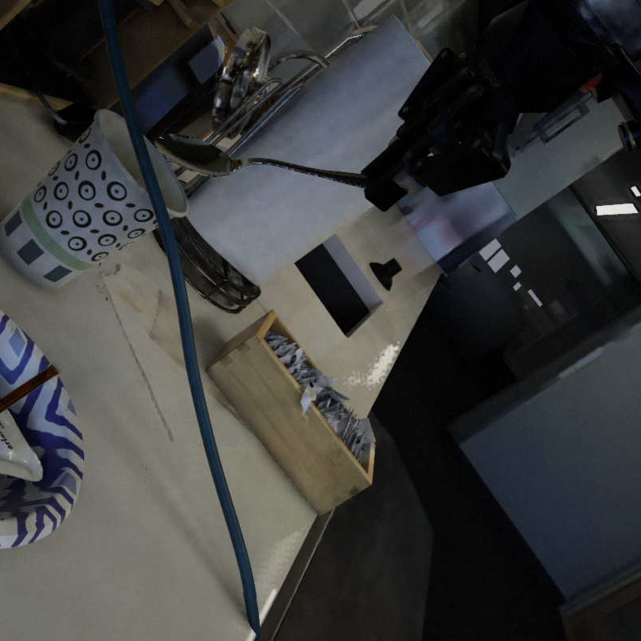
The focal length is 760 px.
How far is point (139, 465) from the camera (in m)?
0.508
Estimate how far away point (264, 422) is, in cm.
68.7
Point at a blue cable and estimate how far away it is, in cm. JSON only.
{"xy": [186, 326], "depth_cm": 49.0}
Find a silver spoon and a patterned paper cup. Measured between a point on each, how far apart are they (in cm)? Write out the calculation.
Silver spoon: pixel (199, 159), depth: about 52.4 cm
Patterned paper cup: pixel (68, 215), depth: about 49.9 cm
Offset across the image: about 9.2 cm
Depth offset = 52.4 - 49.9 = 2.5 cm
Total distance = sqrt(offset across the image^2 + depth offset^2) = sqrt(9.2^2 + 2.5^2) = 9.5 cm
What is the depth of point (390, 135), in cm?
72.9
